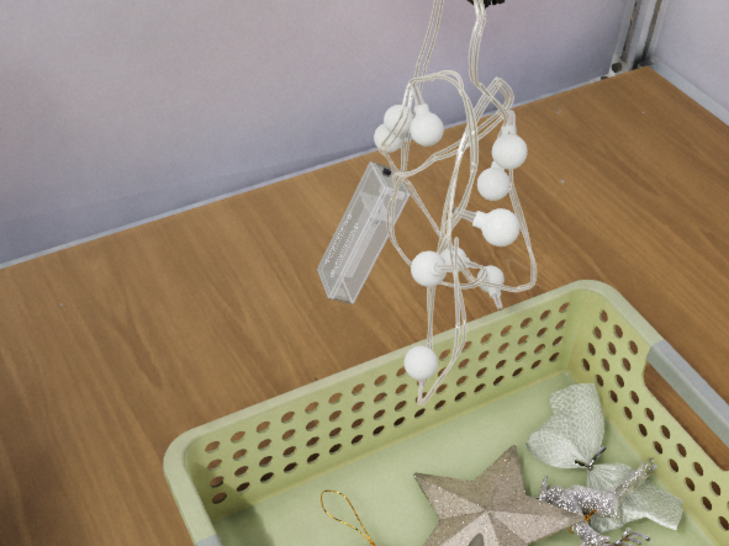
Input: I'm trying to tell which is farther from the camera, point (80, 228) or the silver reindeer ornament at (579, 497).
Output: Point (80, 228) is deeper.
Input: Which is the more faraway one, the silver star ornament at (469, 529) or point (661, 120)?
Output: Point (661, 120) sits farther back.
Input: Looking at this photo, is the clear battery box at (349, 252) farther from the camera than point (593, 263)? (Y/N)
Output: N.
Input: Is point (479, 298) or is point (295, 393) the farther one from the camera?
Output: I'd go with point (479, 298).
